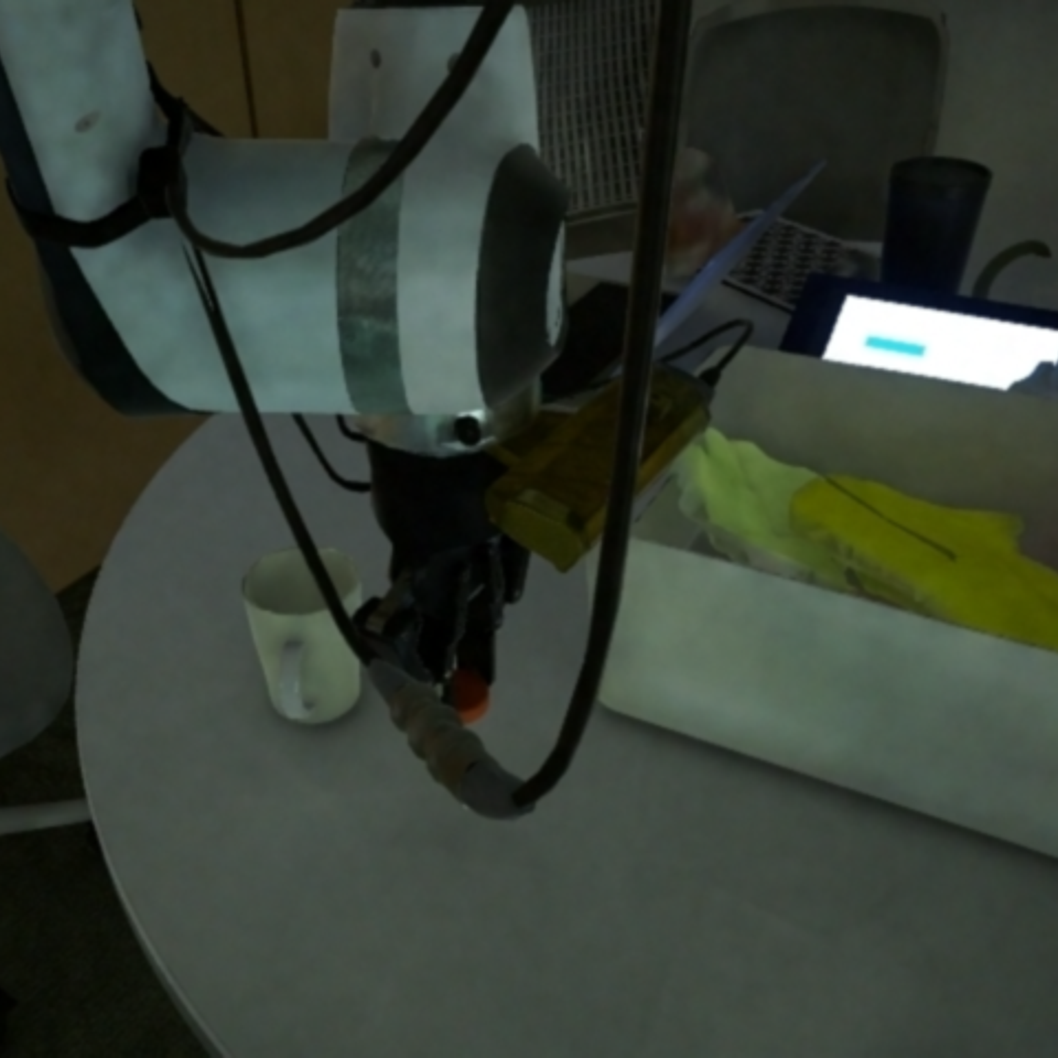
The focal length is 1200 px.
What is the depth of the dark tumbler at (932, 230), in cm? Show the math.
Physical span: about 8.8 cm
Opposite edges: (926, 288), (936, 198)
Span in the image = sqrt((936 - 926)^2 + (288 - 198)^2) = 91 px
Depth = focal length * physical span / span in the image = 1200 * 8.8 / 91 = 116.0 cm
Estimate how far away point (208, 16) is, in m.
2.135
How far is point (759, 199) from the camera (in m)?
1.915
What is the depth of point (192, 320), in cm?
39.2
